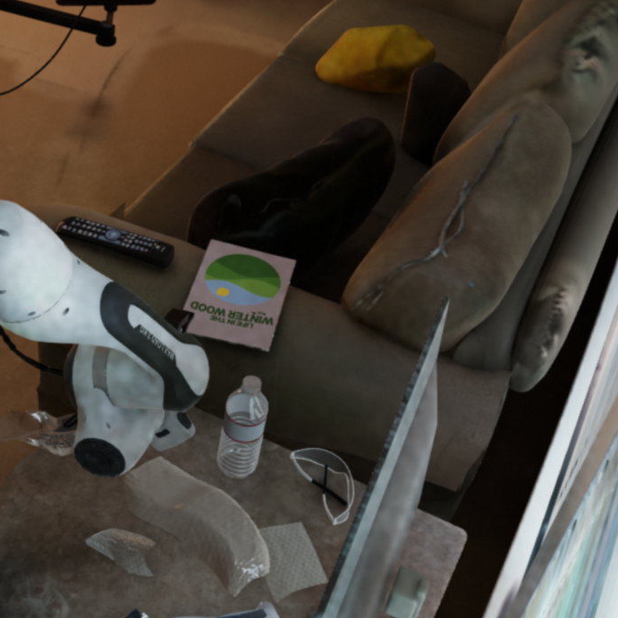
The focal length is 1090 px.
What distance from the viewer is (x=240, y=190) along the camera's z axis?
1.943m

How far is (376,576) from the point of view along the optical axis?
49.65 inches

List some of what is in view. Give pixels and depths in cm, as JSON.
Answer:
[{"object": "translucent plastic packaging", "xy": [187, 505], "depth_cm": 161.0}, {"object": "yellow cloth", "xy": [369, 62], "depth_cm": 276.5}, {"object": "clear plastic water bottle", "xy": [248, 422], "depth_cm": 161.9}, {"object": "sofa back cushion", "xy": [464, 214], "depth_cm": 180.8}]

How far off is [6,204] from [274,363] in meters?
0.714

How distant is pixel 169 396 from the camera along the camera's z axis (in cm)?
134.6

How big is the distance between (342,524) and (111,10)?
981mm

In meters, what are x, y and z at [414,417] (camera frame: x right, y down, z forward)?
(0.134, 0.137, 1.402)

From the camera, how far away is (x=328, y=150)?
2076mm

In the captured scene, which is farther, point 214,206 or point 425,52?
point 425,52

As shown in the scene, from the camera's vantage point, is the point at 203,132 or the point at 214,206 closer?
the point at 214,206

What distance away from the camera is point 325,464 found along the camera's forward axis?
1744mm

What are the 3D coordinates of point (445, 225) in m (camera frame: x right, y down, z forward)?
(0.219, -0.133, 1.759)

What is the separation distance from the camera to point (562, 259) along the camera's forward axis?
6.596ft

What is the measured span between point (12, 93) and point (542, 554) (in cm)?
257.0

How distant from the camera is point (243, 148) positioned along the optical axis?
8.521 feet

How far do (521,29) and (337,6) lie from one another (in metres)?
0.631

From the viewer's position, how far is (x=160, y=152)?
3298 mm

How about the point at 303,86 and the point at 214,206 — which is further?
the point at 303,86
